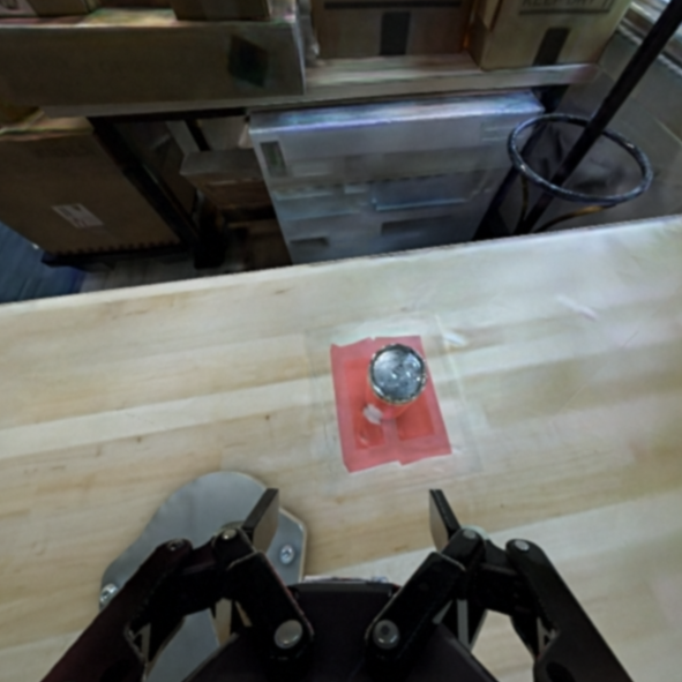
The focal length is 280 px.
The distance from the camera to the large brown box at (67,165) comes out to 0.88 m.
The distance from the camera to the slim drink can at (386,392) comes out to 0.25 m.
The distance from the camera to the spot at pixel (167,113) is 0.74 m.
The spot at pixel (508,386) appears at a camera distance of 0.37 m.
Relative to the camera, the long carton at (21,55) sits at a depth of 0.58 m.
